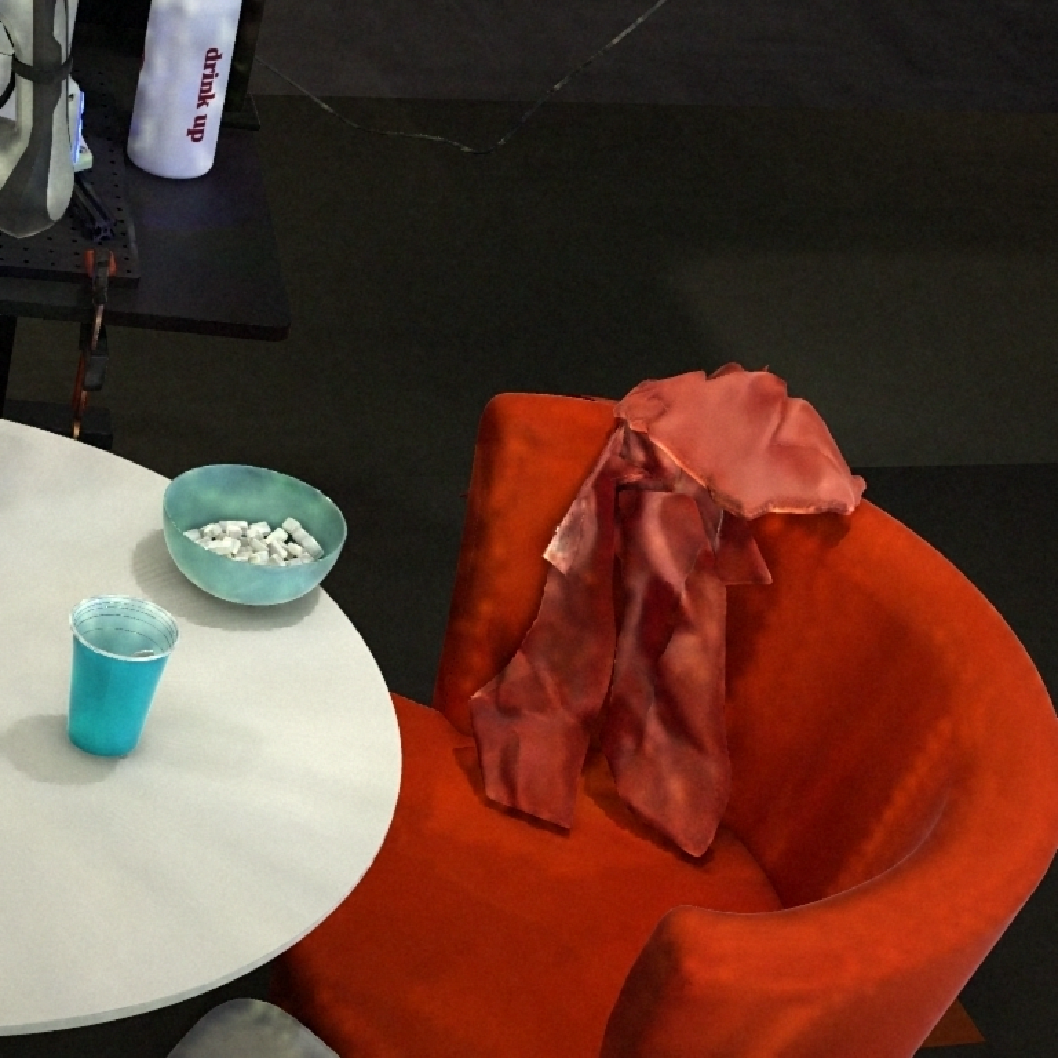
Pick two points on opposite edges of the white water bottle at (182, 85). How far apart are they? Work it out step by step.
True size ≈ 9.1 cm
Edge pixels: (139, 78), (225, 92)
Apparent size = √((225 − 139)² + (92 − 78)²) = 87 px
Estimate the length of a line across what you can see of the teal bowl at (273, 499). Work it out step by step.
True size ≈ 17.3 cm
Edge pixels: (164, 534), (346, 534)
Apparent size = 346 − 164 = 182 px
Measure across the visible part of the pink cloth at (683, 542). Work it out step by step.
True size ≈ 43.0 cm
Edge pixels: (610, 769), (741, 367)
Apparent size = √((741 − 610)² + (769 − 367)²) = 423 px
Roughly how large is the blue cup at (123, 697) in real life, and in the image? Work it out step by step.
True size ≈ 13.7 cm
Edge pixels: (123, 754), (125, 595)
Apparent size = √((125 − 123)² + (754 − 595)²) = 159 px
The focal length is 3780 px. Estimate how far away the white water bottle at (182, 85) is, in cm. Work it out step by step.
Distance from the camera = focal length × true size ÷ apparent size = 3780 × 9.1 ÷ 87 = 395.4 cm
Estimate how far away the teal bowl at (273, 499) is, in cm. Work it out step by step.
Distance from the camera = focal length × true size ÷ apparent size = 3780 × 17.3 ÷ 182 = 359.3 cm
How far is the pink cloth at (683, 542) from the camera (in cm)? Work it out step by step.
Distance from the camera = focal length × true size ÷ apparent size = 3780 × 43.0 ÷ 423 = 384.3 cm
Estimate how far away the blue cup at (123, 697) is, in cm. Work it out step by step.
Distance from the camera = focal length × true size ÷ apparent size = 3780 × 13.7 ÷ 159 = 325.7 cm
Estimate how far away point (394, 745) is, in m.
3.348
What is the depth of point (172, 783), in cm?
323.0
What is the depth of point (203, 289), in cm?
378.1
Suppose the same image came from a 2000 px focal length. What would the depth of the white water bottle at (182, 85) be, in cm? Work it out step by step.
Distance from the camera = focal length × true size ÷ apparent size = 2000 × 9.1 ÷ 87 = 209.2 cm
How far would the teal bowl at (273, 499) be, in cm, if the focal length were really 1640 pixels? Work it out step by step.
Distance from the camera = focal length × true size ÷ apparent size = 1640 × 17.3 ÷ 182 = 155.9 cm
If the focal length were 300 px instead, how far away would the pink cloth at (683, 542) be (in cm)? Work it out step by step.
Distance from the camera = focal length × true size ÷ apparent size = 300 × 43.0 ÷ 423 = 30.5 cm
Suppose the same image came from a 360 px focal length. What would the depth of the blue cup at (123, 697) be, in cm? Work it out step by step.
Distance from the camera = focal length × true size ÷ apparent size = 360 × 13.7 ÷ 159 = 31.0 cm
